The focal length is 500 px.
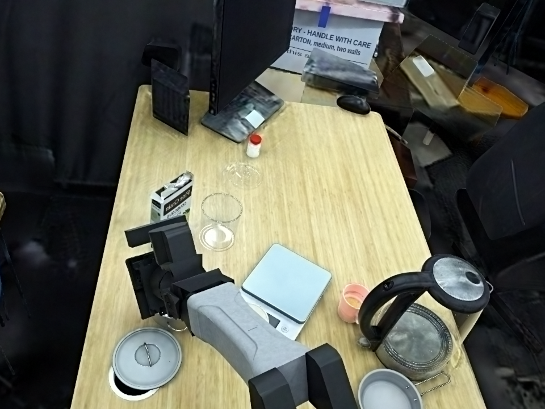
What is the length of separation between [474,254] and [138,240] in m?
2.005

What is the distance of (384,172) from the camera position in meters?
1.396

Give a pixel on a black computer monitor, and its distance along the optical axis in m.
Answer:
[239, 24], 1.131 m

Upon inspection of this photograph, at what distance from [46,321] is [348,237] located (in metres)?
1.166

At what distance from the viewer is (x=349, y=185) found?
1.332 metres

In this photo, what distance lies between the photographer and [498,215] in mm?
1609

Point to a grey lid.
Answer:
[136, 355]

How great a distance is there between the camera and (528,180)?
58.08 inches

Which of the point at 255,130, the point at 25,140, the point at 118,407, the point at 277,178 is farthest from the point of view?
the point at 25,140

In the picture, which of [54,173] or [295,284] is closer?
[295,284]

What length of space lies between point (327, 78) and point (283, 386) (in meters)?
1.320

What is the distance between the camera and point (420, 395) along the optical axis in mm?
920

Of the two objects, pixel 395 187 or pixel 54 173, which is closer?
pixel 395 187

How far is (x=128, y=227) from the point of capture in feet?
3.607

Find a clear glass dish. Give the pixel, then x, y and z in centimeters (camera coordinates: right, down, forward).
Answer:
(238, 175), at (-8.7, -7.3, 126.5)

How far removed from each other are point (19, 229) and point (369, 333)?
160.1cm

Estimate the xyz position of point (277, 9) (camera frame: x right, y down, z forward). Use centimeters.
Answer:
(1.3, -50.7, 129.5)

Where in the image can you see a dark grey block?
(363, 79)

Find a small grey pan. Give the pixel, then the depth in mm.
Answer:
[395, 385], 947 mm

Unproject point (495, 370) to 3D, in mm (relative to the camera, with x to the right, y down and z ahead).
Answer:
(873, 651, 1939)

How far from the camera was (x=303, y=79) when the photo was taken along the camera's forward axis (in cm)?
163.6

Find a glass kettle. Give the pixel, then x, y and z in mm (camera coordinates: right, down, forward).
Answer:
(445,295), at (288, 151, 827)

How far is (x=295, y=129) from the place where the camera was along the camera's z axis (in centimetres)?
146.3
